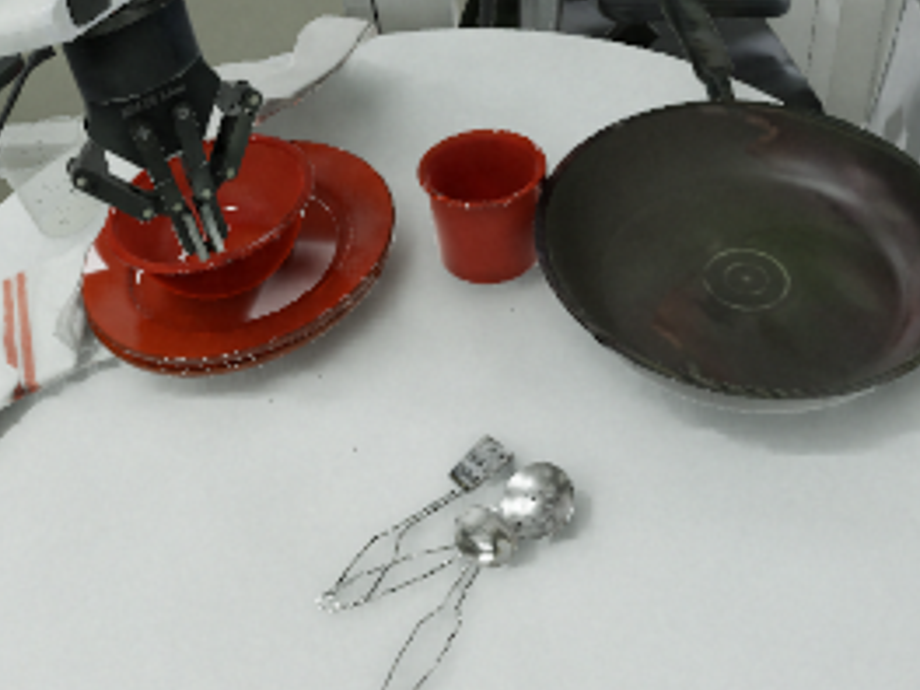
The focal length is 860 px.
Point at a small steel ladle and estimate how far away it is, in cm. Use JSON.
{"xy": [487, 530], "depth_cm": 47.4}
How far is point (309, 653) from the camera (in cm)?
43.4
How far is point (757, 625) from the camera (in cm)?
43.0
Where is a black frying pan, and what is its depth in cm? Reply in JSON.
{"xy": [806, 250], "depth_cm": 63.4}
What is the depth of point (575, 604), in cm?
44.9
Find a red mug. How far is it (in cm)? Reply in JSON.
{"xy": [477, 197], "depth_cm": 67.4}
